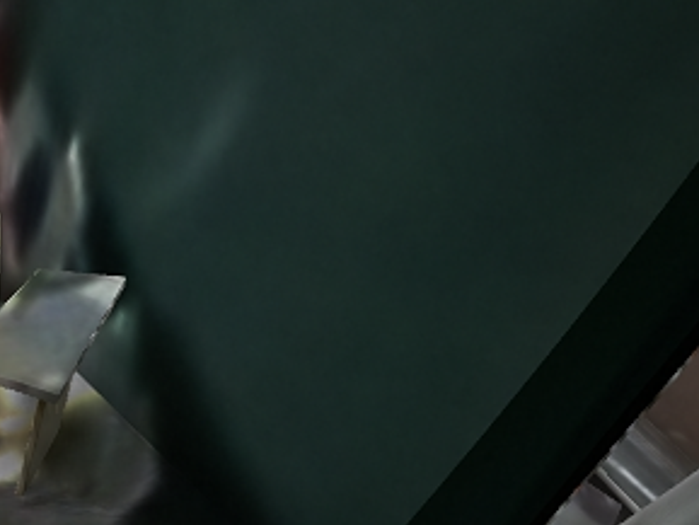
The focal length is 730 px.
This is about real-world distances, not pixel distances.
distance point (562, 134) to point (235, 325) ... 6.4 cm
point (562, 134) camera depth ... 10.3 cm
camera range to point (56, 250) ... 15.9 cm
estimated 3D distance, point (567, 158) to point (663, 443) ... 71.8 cm
